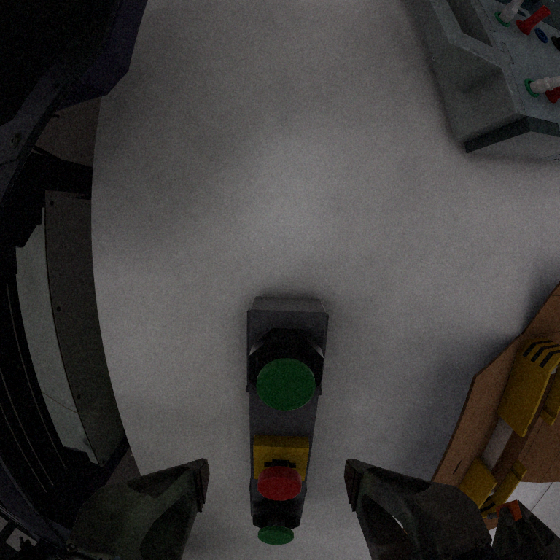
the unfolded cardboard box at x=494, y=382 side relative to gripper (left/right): right
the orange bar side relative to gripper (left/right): right
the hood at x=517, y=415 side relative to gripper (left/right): right
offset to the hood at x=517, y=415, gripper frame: right: 9.5 inches, then down: 1.5 inches, then forward: 3.1 inches
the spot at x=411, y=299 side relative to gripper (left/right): right
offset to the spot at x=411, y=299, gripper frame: right: 4.1 inches, then up: 3.3 inches, then forward: 3.5 inches
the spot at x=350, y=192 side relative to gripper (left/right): right
